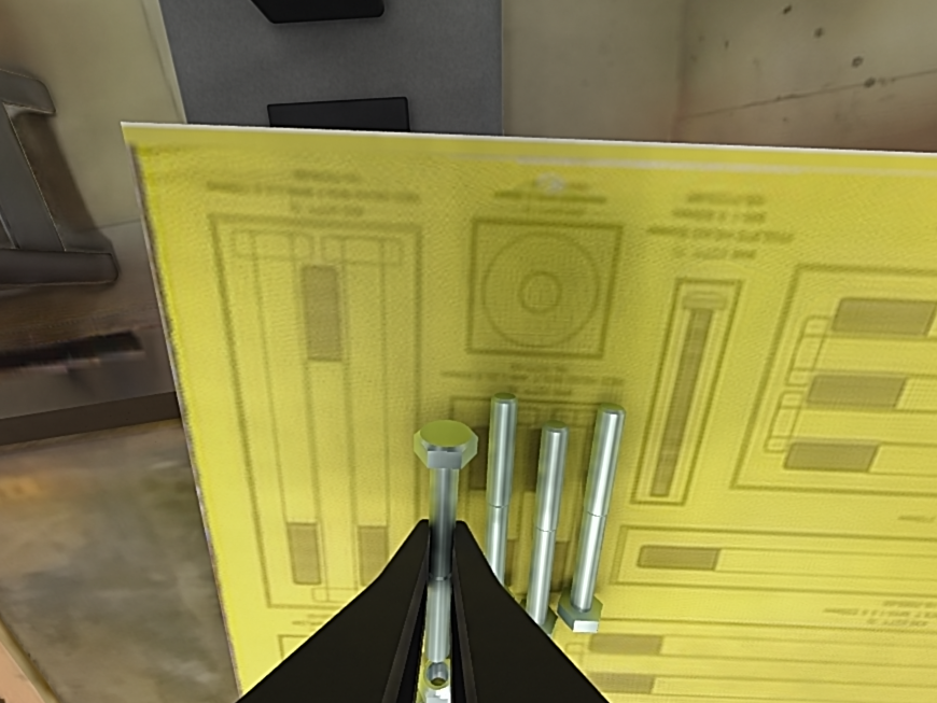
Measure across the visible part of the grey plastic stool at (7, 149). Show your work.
Actual size ≈ 37.4 cm
Edges: (4, 71), (14, 288)
Size in the image = √((14 − 4)² + (288 − 71)²) = 217 px
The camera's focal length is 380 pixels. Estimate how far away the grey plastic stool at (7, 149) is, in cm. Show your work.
Distance from the camera = focal length × actual size ÷ size in the image = 380 × 37.4 ÷ 217 = 65.5 cm
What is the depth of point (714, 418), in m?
0.112
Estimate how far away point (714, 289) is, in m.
0.101
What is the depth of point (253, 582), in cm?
13.3
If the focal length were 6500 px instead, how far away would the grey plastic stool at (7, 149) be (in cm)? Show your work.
Distance from the camera = focal length × actual size ÷ size in the image = 6500 × 37.4 ÷ 217 = 1120.3 cm
